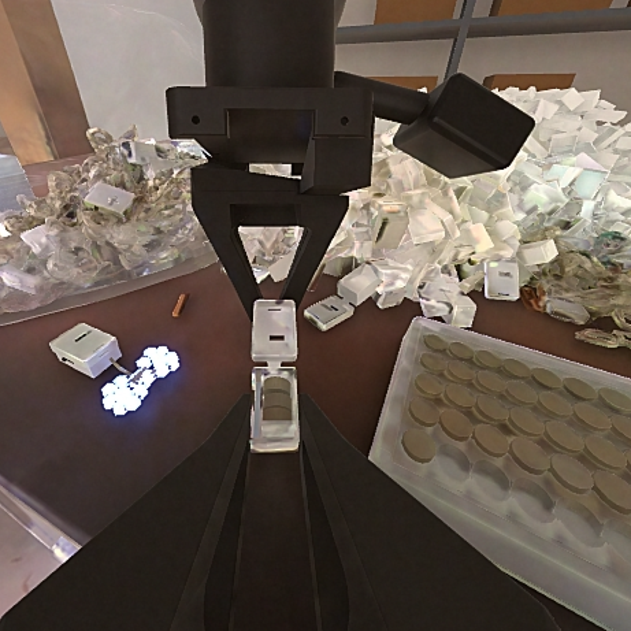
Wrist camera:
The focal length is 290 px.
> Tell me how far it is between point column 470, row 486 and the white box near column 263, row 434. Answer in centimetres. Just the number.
7.0
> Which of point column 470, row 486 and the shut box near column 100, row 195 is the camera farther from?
shut box near column 100, row 195
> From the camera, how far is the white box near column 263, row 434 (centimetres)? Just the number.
11.3
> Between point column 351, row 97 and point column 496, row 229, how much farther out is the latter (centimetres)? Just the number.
14.2
